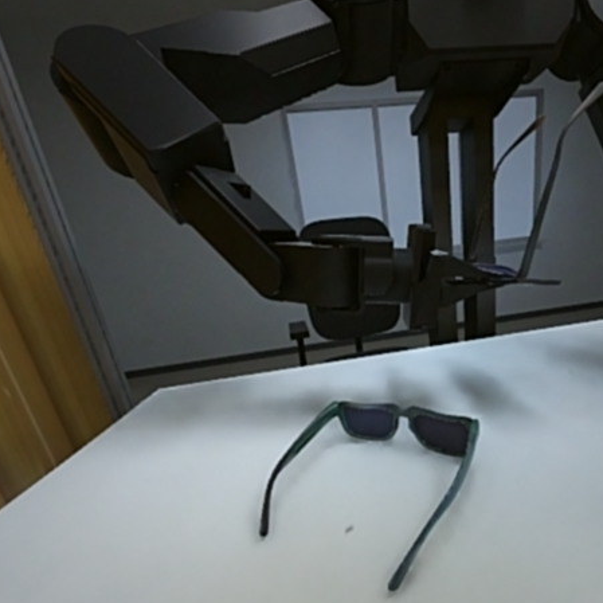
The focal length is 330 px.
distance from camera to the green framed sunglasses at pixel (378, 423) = 297 millimeters.
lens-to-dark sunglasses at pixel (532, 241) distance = 237 millimeters.
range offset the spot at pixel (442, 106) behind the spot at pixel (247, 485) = 372 millimeters.
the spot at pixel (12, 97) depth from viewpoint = 621 millimeters.
